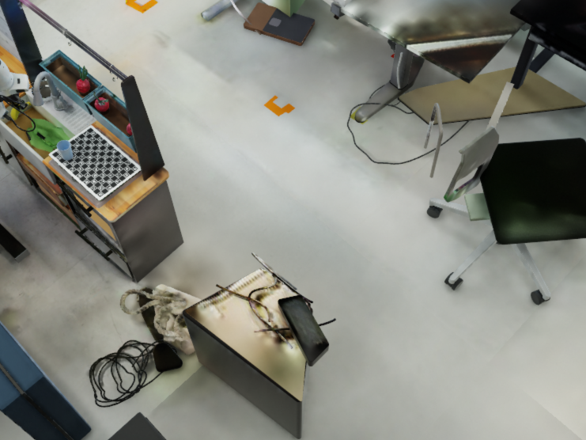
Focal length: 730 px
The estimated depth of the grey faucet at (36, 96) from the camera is 2.7m.
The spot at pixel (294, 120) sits 3.6m from the camera.
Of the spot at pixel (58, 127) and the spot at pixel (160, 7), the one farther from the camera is the spot at pixel (160, 7).
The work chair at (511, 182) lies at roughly 2.8m from the camera.
